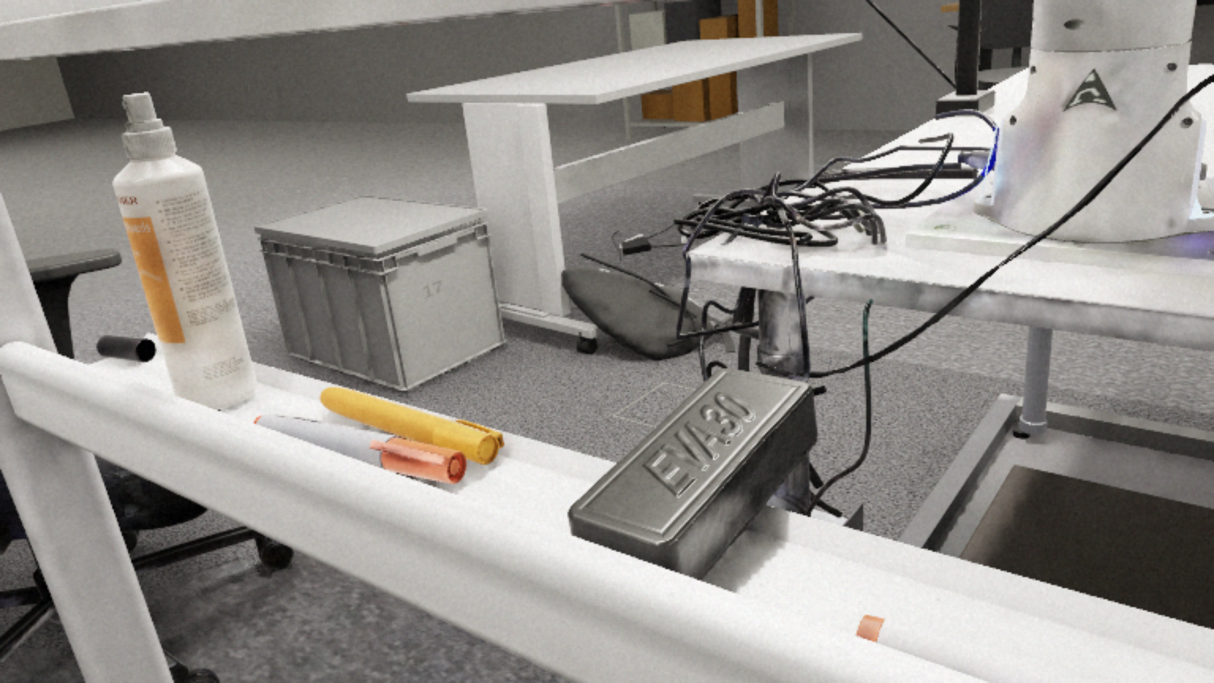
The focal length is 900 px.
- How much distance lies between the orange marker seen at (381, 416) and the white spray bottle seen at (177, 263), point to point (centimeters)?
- 15.3 centimeters
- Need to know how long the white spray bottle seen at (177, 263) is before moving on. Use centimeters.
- 15.1 centimeters
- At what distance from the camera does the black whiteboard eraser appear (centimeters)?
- 38.5 centimeters
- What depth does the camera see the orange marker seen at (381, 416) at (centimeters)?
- 49.2 centimeters
